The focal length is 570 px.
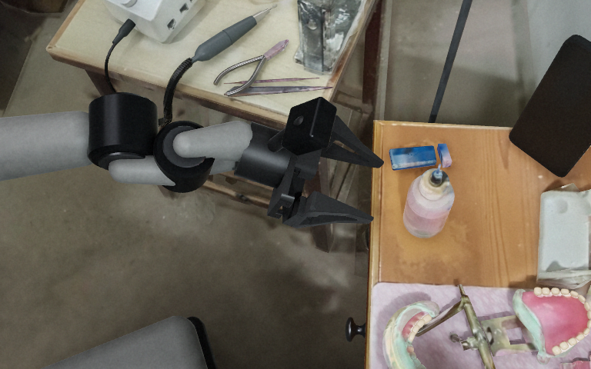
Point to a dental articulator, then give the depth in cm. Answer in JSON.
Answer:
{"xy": [535, 314], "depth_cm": 52.6}

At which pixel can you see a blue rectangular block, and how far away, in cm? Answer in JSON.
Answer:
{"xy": [425, 155], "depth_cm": 65.4}

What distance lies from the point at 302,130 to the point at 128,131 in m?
0.16

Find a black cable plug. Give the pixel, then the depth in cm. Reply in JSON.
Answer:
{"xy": [123, 34], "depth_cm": 89.7}

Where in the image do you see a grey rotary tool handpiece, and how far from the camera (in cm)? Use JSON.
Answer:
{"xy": [207, 54], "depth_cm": 88.0}

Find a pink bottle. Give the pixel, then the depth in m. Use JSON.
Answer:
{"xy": [427, 217], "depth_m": 0.566}

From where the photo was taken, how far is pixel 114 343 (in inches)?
45.73

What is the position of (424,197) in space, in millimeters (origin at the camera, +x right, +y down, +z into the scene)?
(124, 12, 552)

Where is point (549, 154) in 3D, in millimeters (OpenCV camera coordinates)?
(278, -33, 627)

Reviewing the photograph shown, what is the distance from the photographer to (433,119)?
0.76m

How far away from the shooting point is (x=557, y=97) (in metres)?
0.57

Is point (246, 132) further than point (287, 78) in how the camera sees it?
No

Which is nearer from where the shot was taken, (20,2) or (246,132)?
(246,132)

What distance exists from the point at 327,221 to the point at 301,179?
52 mm

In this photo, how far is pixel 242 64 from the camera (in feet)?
2.91

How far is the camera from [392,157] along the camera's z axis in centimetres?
65.7

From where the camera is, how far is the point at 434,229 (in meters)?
0.60

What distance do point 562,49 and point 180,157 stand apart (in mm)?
370

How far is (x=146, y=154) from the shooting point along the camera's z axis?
53.0 cm

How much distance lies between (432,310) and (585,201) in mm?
216

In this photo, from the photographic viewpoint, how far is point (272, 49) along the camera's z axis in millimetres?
891

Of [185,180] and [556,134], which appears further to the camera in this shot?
[556,134]
